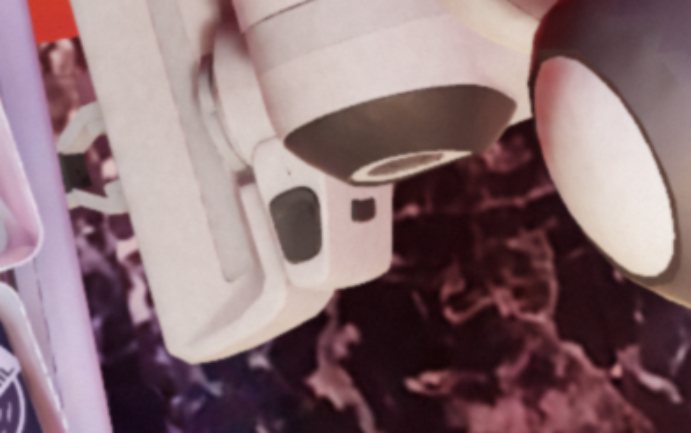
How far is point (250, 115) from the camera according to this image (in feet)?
4.46

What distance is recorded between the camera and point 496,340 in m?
2.39

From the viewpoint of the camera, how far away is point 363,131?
1243mm

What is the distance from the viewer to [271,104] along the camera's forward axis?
1.26m

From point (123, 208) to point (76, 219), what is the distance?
0.93 m

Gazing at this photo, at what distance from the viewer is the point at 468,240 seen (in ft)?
7.85

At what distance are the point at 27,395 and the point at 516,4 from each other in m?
0.39

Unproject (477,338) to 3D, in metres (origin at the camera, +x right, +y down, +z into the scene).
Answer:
(0.098, 0.091, 2.384)

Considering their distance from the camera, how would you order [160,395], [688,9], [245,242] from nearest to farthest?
[688,9] < [245,242] < [160,395]

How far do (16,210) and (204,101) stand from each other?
0.11 metres

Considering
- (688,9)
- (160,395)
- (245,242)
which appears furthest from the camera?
(160,395)

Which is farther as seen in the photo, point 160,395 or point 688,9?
point 160,395

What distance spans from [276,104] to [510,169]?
115.4 centimetres

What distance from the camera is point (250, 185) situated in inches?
54.31

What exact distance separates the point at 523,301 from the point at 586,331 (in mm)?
53

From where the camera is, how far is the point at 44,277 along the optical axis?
1349mm

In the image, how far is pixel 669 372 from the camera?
2402mm

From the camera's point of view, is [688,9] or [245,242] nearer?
[688,9]

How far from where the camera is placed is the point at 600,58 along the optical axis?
86.1 cm

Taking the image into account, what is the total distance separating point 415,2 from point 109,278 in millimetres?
1135

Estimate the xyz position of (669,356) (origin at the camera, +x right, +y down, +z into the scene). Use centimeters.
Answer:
(24.2, 10.5, 240.3)

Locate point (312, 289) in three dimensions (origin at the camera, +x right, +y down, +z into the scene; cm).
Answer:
(-1.4, 3.1, 137.4)
